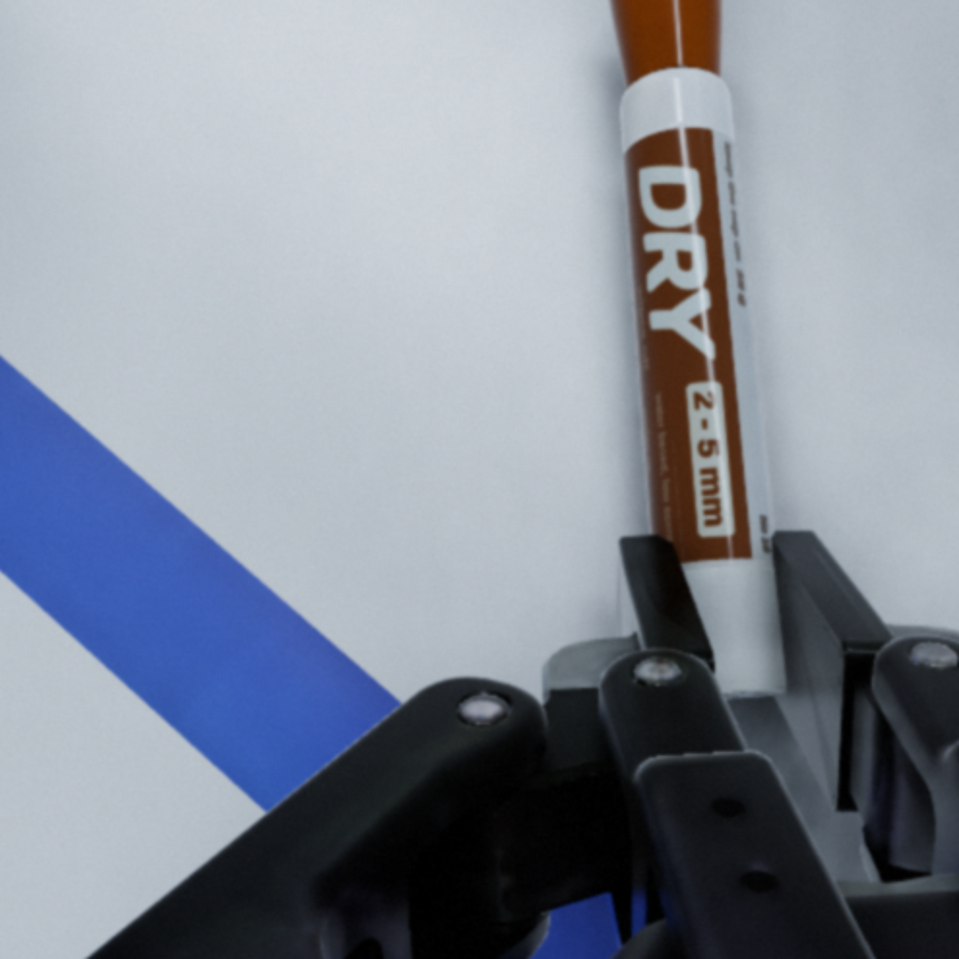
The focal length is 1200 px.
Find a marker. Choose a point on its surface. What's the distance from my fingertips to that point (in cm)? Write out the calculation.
Where the fingertips would meet: at (712, 602), depth ≈ 17.0 cm
Marker: at (702, 186), depth ≈ 17.3 cm
Ahead = object depth - fingertip depth = 17.3 - 17.0 = 0.3 cm
Right of the fingertips ≈ -0.1 cm
Down from the fingertips ≈ -6.0 cm
Straight-line distance = √(ahead² + right² + down²) = √(0.3² + (-0.1)² + (-6.0)²) = 6.0 cm
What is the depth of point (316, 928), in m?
0.089
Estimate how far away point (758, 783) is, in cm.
9.7
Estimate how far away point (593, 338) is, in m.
0.193
